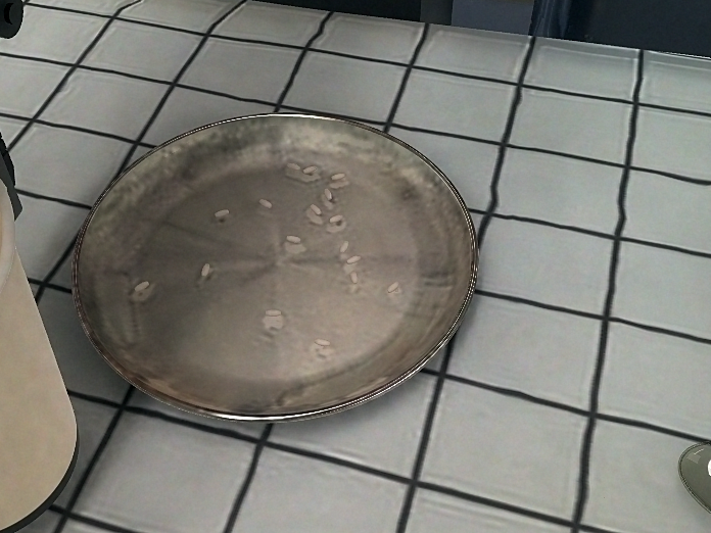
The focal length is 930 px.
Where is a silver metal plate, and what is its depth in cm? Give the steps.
Location: (398, 189)
Opposite edges: (71, 267), (479, 267)
Size in the image = 479 − 71 = 408 px
Actual size ≈ 13.8 cm
Distance = focal length × actual size ÷ size in the image = 930 × 13.8 ÷ 408 = 31.5 cm
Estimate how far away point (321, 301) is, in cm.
31.7
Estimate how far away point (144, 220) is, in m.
0.344
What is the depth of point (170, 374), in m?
0.297
